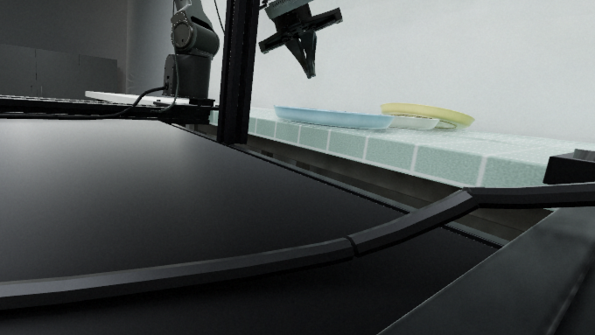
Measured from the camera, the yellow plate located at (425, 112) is 62 centimetres away.
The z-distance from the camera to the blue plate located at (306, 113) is 37 centimetres.
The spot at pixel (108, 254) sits 7 centimetres from the camera.
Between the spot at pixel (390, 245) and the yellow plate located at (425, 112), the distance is 59 centimetres.
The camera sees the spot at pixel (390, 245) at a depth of 9 centimetres.
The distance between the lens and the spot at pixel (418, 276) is 10 centimetres.
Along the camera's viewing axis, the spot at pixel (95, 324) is 5 centimetres out.
